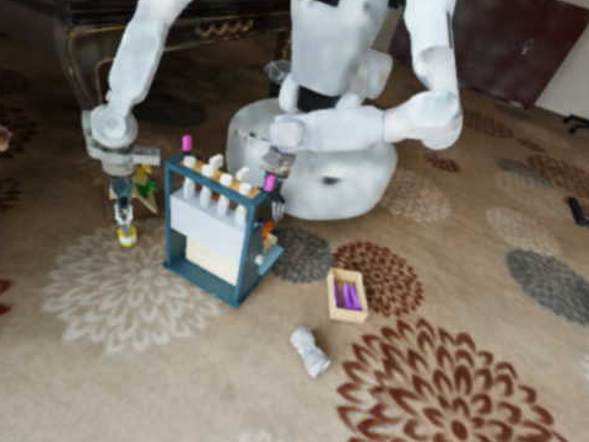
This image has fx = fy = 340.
<question>Less than 1 m between the lens and the grey crushed can located at (312, 356)? (yes/no)</question>
<answer>yes</answer>
<question>Is the open wooden box located at (351, 278) more in the foreground than the spot at (168, 357)? (yes/no)</question>
<answer>no</answer>
<question>Depth reading at the spot at (135, 186)? Use a full sentence.</question>
<answer>The distance between the camera and the spot at (135, 186) comes out to 1.032 m.</answer>
